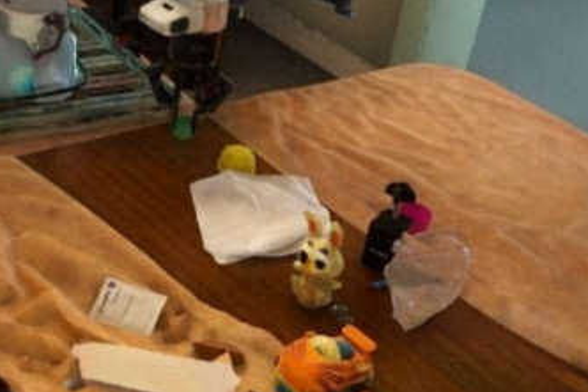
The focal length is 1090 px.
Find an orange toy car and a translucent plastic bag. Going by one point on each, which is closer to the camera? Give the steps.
Orange toy car: at (330, 371), depth: about 123.7 cm
Translucent plastic bag: at (440, 272), depth: about 147.6 cm
Depths: 123.7 < 147.6
Closer: orange toy car
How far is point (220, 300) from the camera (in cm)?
141.2
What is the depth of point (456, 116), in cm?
198.7
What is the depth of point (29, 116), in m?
1.748
